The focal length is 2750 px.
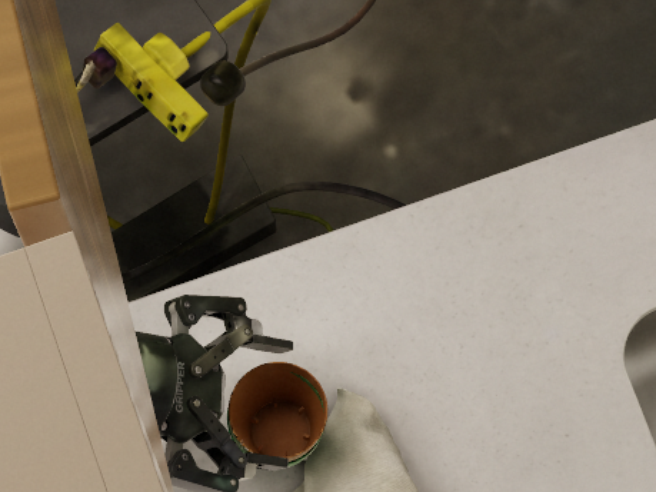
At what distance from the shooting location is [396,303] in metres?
2.250

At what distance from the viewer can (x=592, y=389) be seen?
2230 millimetres

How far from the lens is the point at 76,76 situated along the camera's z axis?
2.345 m

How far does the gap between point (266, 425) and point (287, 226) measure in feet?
3.207

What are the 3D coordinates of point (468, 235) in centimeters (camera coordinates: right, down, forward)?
(11.5, -0.9, 226.5)

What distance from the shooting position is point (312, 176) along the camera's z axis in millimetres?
3181

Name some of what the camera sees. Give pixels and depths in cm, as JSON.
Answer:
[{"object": "orange cup", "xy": [267, 414], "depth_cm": 220.5}]

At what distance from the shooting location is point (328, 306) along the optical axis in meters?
2.250

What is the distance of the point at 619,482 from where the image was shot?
220.9 cm

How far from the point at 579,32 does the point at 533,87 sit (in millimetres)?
88

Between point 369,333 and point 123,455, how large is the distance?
51.35 inches

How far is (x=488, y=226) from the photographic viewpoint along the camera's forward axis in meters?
2.267

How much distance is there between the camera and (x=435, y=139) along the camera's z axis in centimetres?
319.2

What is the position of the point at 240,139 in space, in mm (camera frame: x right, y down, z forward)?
(-101, -124, 3194)
